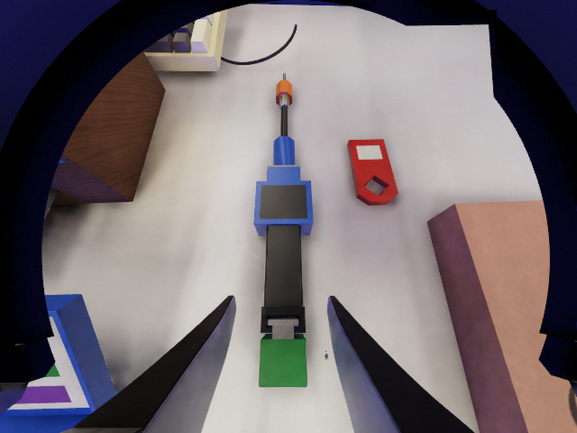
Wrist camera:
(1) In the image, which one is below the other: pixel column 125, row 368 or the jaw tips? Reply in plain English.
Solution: In the image, pixel column 125, row 368 is below the jaw tips.
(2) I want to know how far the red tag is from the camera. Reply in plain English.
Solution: 19.0 centimetres.
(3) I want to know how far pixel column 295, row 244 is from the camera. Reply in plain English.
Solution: 14.3 centimetres.
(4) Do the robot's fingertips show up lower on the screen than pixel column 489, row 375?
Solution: No.
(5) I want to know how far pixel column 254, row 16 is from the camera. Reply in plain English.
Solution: 30.9 centimetres.
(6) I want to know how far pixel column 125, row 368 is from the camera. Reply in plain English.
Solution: 13.6 centimetres.
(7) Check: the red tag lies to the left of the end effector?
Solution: No.
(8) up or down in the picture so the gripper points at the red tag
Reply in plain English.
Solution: Up, as the camera sees it.
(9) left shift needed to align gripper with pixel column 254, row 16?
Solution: Yes.
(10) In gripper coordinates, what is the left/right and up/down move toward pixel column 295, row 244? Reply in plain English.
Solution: It's 0.8 centimetres to the right and 1.1 centimetres up in the gripper's frame.
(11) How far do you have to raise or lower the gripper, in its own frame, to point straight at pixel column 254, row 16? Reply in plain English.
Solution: The up/down move of the end effector in its own frame that lines it up with pixel column 254, row 16 is 24.3 centimetres up.
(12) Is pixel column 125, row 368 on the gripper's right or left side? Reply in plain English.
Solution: Left, no doubt.
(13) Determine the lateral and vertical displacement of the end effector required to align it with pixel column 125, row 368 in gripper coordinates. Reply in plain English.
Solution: The sideways and vertical offset from the gripper's axis to pixel column 125, row 368 is 10.2 centimetres to the left and 6.0 centimetres down.
